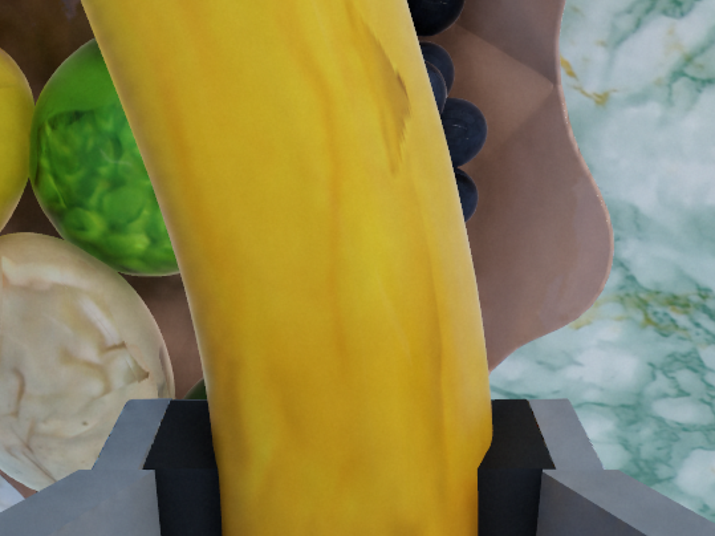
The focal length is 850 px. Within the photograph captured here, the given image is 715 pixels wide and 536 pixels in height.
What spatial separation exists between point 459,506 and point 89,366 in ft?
0.525

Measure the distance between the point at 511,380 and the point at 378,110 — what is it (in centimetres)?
26.2

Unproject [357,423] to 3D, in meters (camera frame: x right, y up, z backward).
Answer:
(0.000, -0.014, -0.073)

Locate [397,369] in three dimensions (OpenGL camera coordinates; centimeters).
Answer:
(0.3, -0.9, -7.2)

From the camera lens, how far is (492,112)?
0.805ft

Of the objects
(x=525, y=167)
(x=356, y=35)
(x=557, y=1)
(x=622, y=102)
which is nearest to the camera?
(x=356, y=35)

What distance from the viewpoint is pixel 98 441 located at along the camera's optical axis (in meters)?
0.226

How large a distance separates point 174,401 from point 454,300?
0.037 metres

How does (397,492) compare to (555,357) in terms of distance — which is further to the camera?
(555,357)

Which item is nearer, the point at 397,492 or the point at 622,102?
the point at 397,492

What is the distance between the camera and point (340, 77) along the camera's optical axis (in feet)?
0.217

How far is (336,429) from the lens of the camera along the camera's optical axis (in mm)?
74

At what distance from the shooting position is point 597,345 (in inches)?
12.34

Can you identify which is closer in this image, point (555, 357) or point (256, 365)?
point (256, 365)

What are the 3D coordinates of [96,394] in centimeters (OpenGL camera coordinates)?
(-6.8, -3.3, -22.1)

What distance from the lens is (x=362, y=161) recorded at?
6.8 centimetres

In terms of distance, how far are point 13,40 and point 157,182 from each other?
8.53 inches

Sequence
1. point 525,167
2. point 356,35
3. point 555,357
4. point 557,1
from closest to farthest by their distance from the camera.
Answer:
1. point 356,35
2. point 557,1
3. point 525,167
4. point 555,357

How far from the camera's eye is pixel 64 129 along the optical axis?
0.725ft

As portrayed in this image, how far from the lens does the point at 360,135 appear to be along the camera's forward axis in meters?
0.068

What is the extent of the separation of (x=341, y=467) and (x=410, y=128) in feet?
0.099

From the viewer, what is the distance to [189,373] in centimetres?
29.2

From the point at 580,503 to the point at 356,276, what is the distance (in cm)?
3.1
